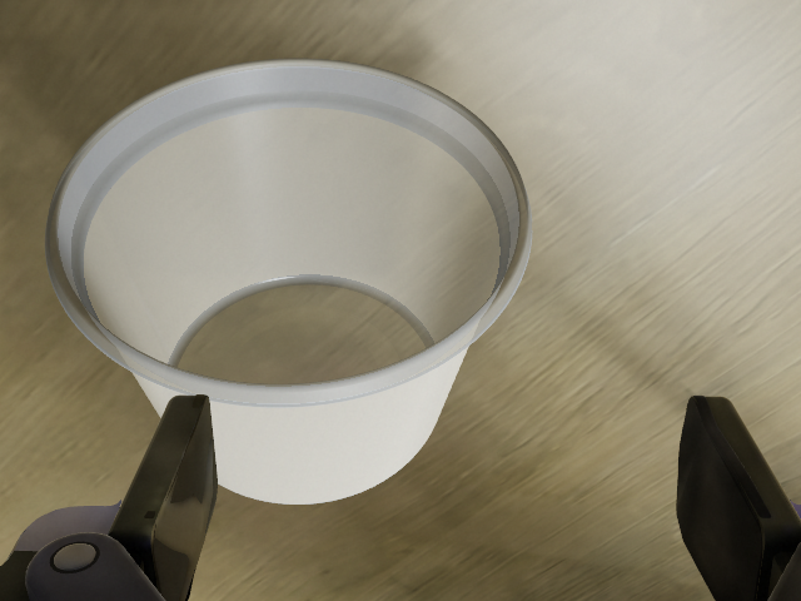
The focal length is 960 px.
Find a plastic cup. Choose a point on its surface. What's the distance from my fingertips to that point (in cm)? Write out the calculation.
Where the fingertips would meet: pixel (444, 412), depth: about 17.2 cm
Plastic cup: pixel (264, 259), depth: about 31.1 cm
Forward = object depth - fingertip depth = 31.1 - 17.2 = 13.9 cm
Right of the fingertips: about -5.2 cm
Down from the fingertips: about -3.3 cm
Distance = sqrt(forward^2 + right^2 + down^2) = sqrt(13.9^2 + (-5.2)^2 + (-3.3)^2) = 15.2 cm
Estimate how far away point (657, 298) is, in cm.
33.3
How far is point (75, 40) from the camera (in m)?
0.27
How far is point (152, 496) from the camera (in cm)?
13.1
